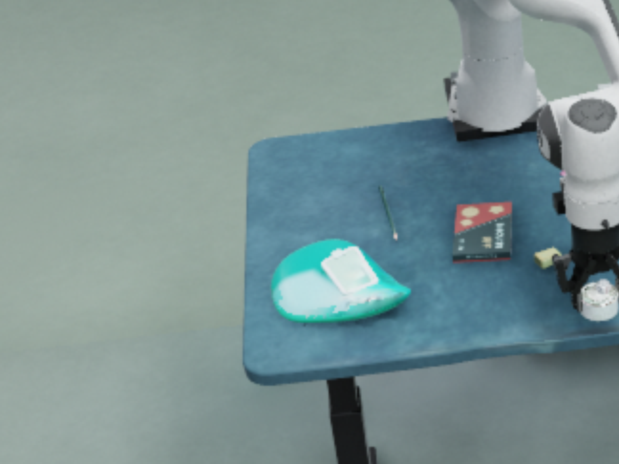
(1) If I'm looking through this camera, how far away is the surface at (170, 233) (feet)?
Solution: From the lens, the surface at (170, 233) is about 13.6 feet away.
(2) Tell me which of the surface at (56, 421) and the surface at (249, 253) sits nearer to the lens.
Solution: Of the surface at (56, 421) and the surface at (249, 253), the shallower in depth is the surface at (249, 253).
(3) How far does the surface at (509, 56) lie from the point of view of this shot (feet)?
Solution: The camera sees the surface at (509, 56) at a depth of 9.5 feet.
